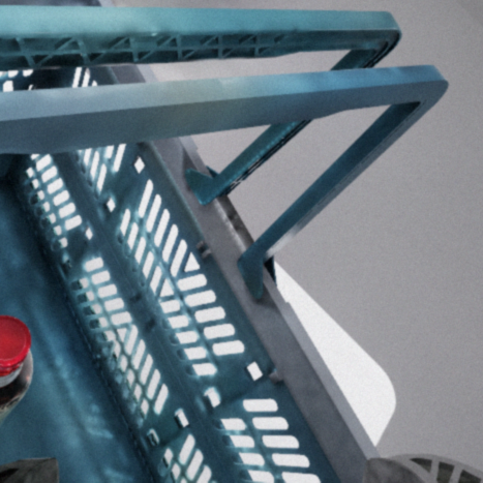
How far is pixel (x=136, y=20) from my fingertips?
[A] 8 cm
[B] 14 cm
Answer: [B]
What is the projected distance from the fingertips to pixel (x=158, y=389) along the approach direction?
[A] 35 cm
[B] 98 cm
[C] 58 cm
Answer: [A]
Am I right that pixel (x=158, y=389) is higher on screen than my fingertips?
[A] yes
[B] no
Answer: [A]
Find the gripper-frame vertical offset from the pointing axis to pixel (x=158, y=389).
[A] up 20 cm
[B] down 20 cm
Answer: [B]
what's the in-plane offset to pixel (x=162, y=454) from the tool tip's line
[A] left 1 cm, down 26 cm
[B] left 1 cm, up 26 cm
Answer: [A]
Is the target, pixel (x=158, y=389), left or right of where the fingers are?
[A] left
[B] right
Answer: [A]
